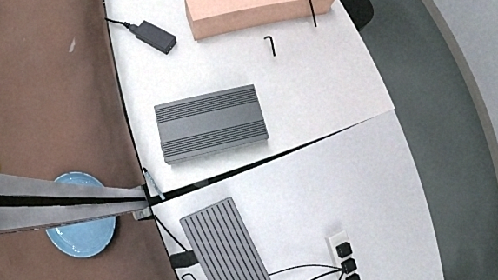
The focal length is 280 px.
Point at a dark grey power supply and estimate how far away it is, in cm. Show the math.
Location: (219, 115)
Edge pixels: (159, 136), (261, 112)
Span in pixels = √((261 − 159)² + (136 − 112)²) = 105 px
Actual span ≈ 22.5 cm
Depth = focal length × actual span ÷ span in pixels = 280 × 22.5 ÷ 105 = 60.0 cm
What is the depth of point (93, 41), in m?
0.667
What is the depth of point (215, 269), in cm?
52.7
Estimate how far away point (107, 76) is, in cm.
64.9
